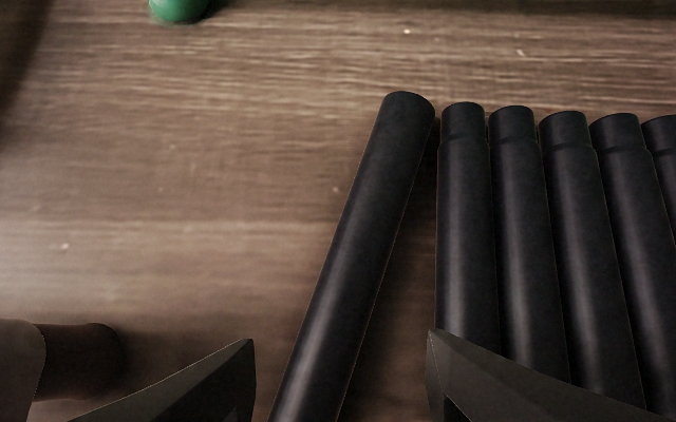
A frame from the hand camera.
**Question:** How much more must the gripper move forward for its fingers to be level with the long black tube at pixel x=331, y=310? No need to be exact. Say it as you would aloud.
**Answer:** Four centimetres.

**Question:** Which is more near to the fingers, the point at x=607, y=381 or the point at x=66, y=269?
**Answer:** The point at x=607, y=381.

**Question:** Left or right of the gripper: the point at x=649, y=300?
**Answer:** Right.

